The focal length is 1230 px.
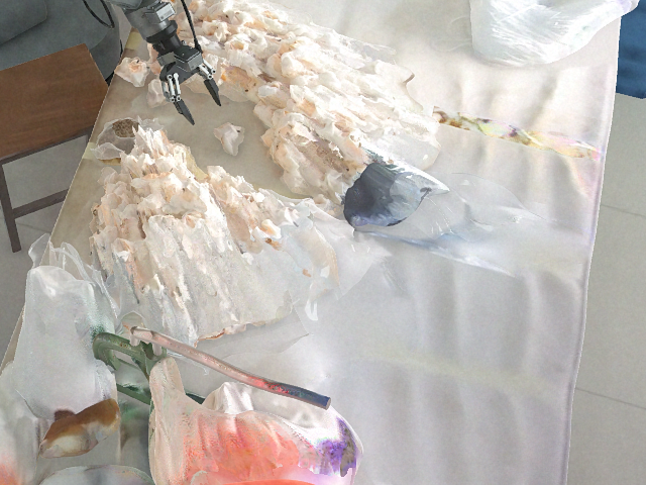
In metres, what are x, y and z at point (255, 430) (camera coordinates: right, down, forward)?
(-0.114, 0.319, 2.090)

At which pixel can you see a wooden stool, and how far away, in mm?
(57,81), 3037 mm

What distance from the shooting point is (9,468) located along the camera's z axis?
87.20 inches

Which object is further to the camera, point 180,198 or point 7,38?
point 7,38

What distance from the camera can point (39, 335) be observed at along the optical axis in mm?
2296

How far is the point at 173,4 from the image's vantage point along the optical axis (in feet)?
9.247

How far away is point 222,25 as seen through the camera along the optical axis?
8.897 feet

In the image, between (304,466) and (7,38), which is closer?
(304,466)

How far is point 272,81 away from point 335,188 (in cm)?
29.0

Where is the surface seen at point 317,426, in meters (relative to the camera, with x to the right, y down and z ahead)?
(-0.010, 0.319, 2.132)

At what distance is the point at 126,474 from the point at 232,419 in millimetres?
265

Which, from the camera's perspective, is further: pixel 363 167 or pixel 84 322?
pixel 363 167

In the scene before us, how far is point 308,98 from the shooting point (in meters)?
2.612

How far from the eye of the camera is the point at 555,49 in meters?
2.817

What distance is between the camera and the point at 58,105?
300.1cm

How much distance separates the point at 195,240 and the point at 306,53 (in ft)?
1.782

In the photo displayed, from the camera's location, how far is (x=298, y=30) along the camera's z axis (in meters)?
2.776

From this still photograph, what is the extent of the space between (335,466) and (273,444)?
0.389ft
